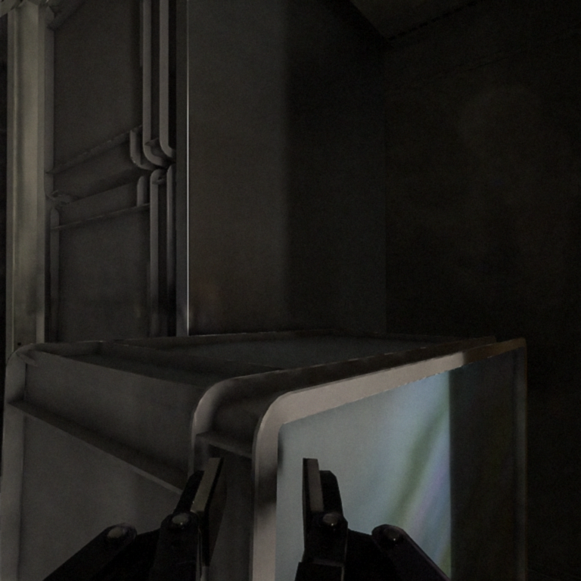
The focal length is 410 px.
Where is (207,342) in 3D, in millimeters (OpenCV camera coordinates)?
(-109, 68, 535)

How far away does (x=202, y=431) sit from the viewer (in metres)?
0.194

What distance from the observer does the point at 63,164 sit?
2.481 feet

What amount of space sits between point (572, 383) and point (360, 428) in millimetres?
713

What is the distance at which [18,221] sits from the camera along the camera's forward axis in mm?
824

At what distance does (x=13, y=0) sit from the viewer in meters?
0.751

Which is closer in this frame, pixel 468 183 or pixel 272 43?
pixel 272 43

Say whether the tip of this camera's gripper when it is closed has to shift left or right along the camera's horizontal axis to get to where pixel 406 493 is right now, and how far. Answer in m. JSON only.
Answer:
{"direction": "right", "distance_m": 0.100}

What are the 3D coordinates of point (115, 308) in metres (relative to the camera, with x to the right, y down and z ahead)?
(-0.293, 0.030, 0.682)

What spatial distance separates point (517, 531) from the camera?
61.2 centimetres

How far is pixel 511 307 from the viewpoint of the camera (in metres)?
0.837

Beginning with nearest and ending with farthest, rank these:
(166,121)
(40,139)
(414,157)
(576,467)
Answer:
1. (166,121)
2. (576,467)
3. (40,139)
4. (414,157)

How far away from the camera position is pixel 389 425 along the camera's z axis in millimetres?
291

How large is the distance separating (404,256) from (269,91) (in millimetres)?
505

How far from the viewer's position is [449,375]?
393mm

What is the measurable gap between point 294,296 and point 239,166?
0.234 meters

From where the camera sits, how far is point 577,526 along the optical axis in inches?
30.03

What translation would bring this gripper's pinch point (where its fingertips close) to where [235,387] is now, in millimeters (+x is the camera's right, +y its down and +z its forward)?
(-17, -31, 34)

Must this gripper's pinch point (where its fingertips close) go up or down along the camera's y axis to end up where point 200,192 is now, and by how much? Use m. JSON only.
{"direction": "up", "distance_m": 0.214}

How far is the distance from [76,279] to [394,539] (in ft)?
2.589

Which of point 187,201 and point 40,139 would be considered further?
point 40,139

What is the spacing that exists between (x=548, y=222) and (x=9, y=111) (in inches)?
43.74

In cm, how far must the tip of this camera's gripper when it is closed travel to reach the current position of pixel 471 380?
34.5

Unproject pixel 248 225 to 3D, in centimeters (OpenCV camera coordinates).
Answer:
(-6.4, -10.0, 62.0)

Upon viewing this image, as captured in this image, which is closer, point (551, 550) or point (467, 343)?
point (467, 343)

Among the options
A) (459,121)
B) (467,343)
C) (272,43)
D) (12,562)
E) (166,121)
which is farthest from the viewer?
(459,121)

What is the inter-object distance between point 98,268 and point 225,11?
458mm
